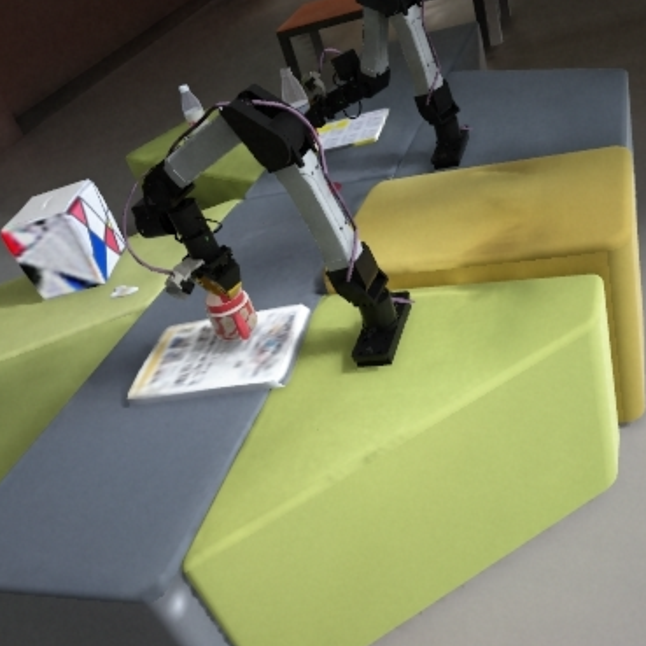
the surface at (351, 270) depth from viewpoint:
4.2 ft.
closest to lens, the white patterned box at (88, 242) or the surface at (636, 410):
The surface at (636, 410).
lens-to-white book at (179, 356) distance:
5.0 ft.
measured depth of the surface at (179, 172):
4.3 ft.
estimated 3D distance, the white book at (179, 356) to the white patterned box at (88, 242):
1.9 ft.
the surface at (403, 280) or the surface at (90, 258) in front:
The surface at (403, 280).
